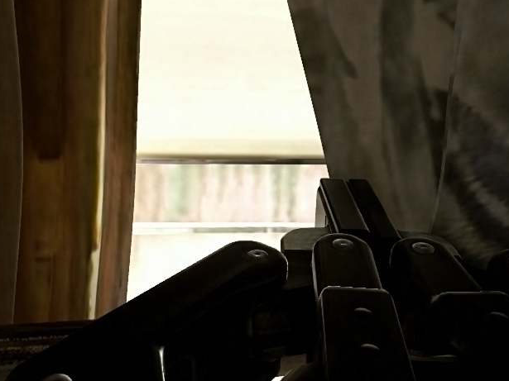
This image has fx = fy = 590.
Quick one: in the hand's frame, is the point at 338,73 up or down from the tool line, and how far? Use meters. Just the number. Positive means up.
0.03

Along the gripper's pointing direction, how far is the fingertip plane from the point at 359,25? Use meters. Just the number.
0.04

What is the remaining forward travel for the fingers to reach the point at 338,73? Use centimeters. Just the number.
3

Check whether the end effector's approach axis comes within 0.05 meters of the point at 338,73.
yes

